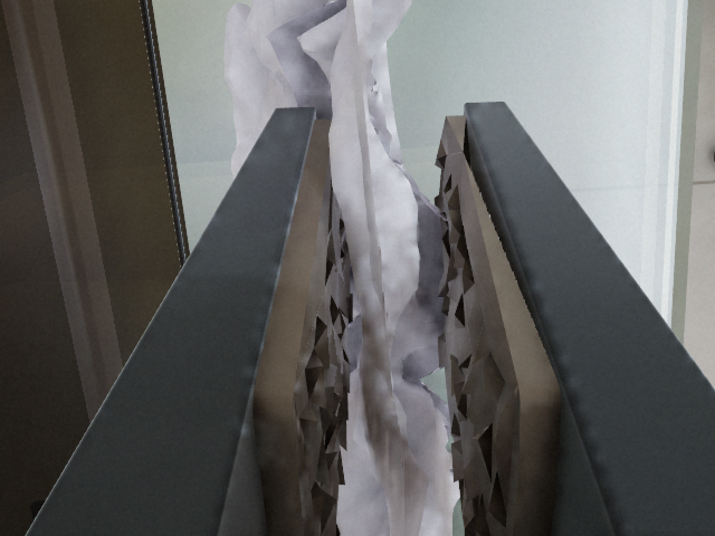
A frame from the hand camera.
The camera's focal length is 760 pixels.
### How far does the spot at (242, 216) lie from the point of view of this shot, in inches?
I'd estimate 2.1 inches.

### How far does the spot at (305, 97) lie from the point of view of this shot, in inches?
I'd estimate 3.0 inches.

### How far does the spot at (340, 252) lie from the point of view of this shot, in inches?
I'd estimate 2.6 inches.

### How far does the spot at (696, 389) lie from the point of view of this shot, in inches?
I'd estimate 1.4 inches.

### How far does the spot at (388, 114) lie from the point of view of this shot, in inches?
I'd estimate 2.8 inches.

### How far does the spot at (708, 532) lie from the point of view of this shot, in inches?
I'd estimate 1.1 inches.

